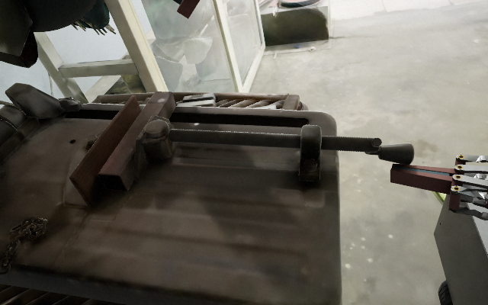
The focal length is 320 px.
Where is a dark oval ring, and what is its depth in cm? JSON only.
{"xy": [304, 4], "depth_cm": 184.4}
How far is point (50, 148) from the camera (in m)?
0.45
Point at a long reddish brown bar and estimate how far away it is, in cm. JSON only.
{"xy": [112, 170], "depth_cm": 36.4}
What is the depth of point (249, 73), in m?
1.69
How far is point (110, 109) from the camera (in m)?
0.51
